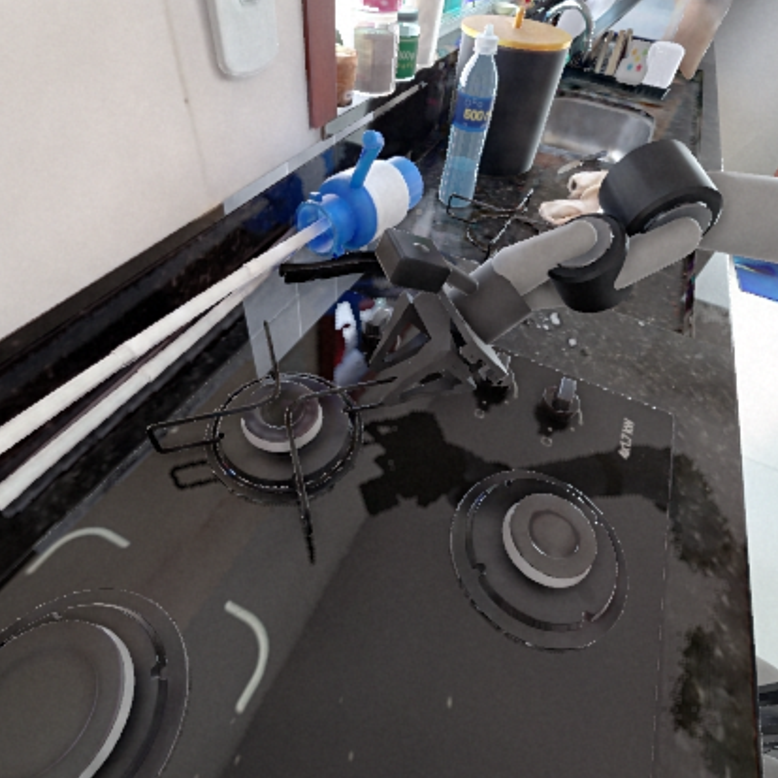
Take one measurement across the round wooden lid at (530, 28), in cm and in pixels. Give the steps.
Actual span ≈ 18.4 cm
Endpoints: (465, 18), (570, 35)
Span in pixels = sqrt((570 - 465)^2 + (35 - 18)^2) = 106 px
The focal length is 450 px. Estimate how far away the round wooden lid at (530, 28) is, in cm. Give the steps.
Depth = focal length * actual span / span in pixels = 450 * 18.4 / 106 = 78.1 cm
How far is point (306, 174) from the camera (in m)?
0.590
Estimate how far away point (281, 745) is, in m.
0.278
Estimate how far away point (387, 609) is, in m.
0.334
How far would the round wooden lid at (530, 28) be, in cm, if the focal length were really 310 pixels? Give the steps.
Depth = focal length * actual span / span in pixels = 310 * 18.4 / 106 = 53.8 cm
